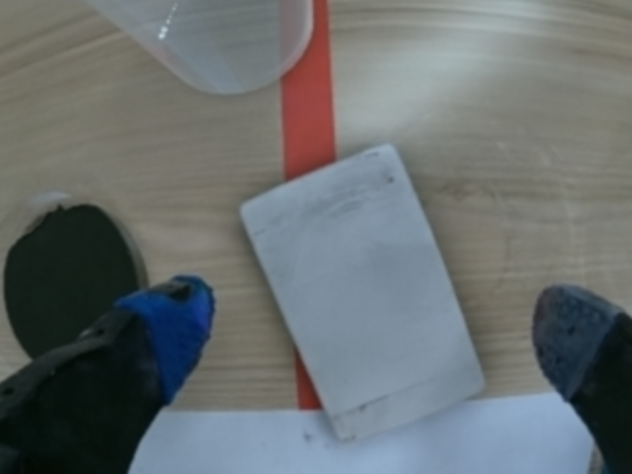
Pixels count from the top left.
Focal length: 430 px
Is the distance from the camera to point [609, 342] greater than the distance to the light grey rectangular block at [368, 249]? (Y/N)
N

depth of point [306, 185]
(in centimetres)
about 15.5 centimetres

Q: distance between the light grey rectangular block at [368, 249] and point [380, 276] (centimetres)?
about 1.1 centimetres

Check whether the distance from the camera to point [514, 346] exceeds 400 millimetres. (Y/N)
N

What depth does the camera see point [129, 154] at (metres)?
about 0.172 metres

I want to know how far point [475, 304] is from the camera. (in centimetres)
about 16.4 centimetres

